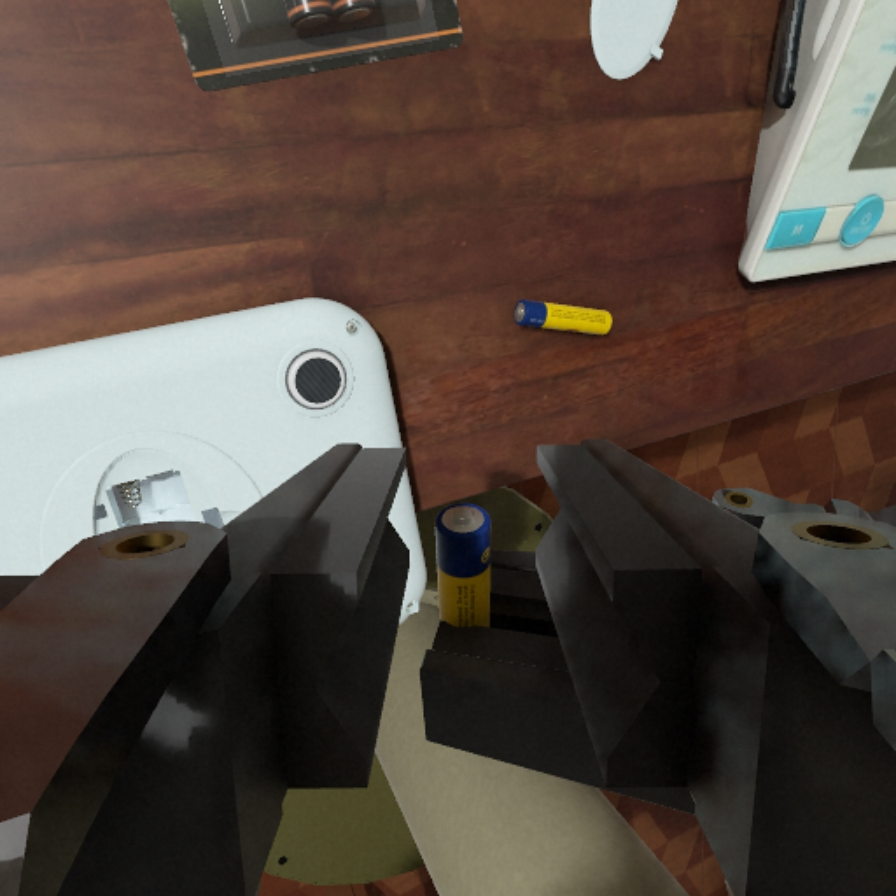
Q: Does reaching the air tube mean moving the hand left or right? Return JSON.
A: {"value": "right"}
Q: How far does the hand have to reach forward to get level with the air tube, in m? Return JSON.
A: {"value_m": 0.176}
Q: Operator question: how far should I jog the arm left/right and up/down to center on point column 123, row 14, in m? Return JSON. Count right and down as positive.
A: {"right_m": -0.100, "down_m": -0.119}
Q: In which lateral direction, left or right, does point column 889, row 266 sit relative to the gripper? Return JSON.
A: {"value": "right"}
